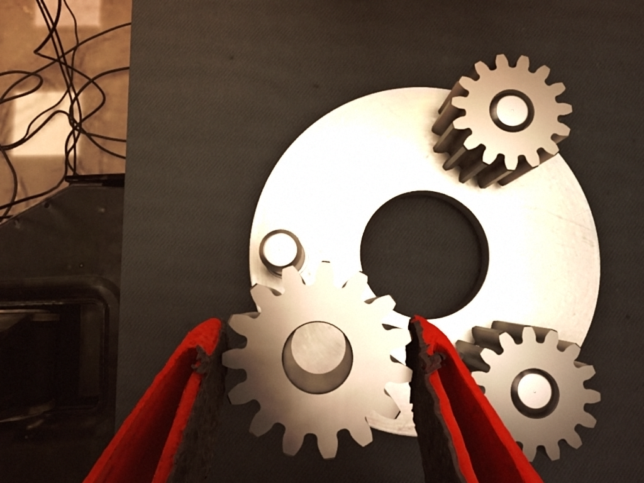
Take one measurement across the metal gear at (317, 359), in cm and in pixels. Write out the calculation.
Actual size ≈ 3.8 cm
Opposite edges: (221, 363), (394, 357)
Size in the image = sqrt((394 - 221)^2 + (363 - 357)^2) = 173 px
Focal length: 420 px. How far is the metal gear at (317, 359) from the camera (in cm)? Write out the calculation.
Distance = focal length * actual size / size in the image = 420 * 3.8 / 173 = 9.2 cm
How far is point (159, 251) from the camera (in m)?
0.173
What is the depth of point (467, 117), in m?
0.145
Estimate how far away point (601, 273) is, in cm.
17.3
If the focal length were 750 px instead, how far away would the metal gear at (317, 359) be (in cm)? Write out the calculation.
Distance = focal length * actual size / size in the image = 750 * 3.8 / 173 = 16.5 cm
